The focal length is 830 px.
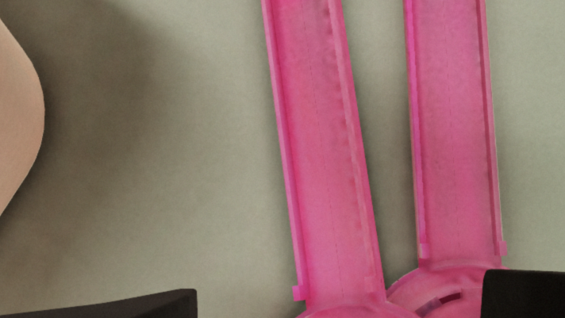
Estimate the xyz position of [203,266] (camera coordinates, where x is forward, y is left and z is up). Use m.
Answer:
(0.242, 0.023, -0.031)

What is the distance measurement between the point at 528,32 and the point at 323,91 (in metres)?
0.065

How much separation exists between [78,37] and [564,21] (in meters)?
0.145

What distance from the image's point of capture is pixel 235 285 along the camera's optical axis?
24.1 centimetres

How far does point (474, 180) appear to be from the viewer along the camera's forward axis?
0.242 metres

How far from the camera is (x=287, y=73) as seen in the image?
24.0 cm

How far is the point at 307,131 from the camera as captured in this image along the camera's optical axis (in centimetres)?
23.6

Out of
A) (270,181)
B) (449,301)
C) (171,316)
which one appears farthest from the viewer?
(270,181)

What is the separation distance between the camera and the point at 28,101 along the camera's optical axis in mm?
213

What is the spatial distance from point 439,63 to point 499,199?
4.3 centimetres

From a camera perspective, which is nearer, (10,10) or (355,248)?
(355,248)

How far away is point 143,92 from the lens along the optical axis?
247mm

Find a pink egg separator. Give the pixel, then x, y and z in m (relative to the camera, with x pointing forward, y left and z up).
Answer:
[311,57], at (0.237, -0.008, 0.029)

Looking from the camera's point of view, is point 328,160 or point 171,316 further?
point 328,160

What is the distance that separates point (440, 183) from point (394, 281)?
31mm

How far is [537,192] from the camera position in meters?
0.243

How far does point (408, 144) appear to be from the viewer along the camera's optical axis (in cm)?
24.5

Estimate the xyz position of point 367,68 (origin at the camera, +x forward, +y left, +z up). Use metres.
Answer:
(0.247, -0.025, 0.027)
